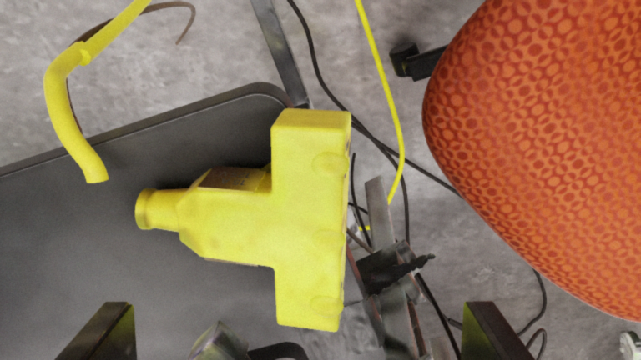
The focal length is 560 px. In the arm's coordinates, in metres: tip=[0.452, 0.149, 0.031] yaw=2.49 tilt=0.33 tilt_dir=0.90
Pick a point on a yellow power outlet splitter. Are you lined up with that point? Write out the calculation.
Yellow power outlet splitter: at (282, 195)
Going straight down, the gripper lands at: (309, 165)
Offset right in the image ≈ -0.012 m
Offset up in the image ≈ -0.015 m
Image right, in the arm's axes = (cos(yaw), sin(yaw)) = (cos(2.49), sin(2.49)) = (-0.795, 0.606)
Image up, in the arm's axes = (-sin(yaw), cos(yaw)) = (-0.606, -0.795)
Move = offset right × image right + offset up × image up = -0.012 × (-0.795, 0.606) + (-0.015) × (-0.606, -0.795) = (0.019, 0.005) m
Target = tip + move = (0.452, 0.149) + (0.019, 0.005) = (0.471, 0.154) m
Distance to move = √(0.019² + 0.005²) = 0.01965 m
Lined up (within 0.02 m)? 0.01965 < 0.02, so yes
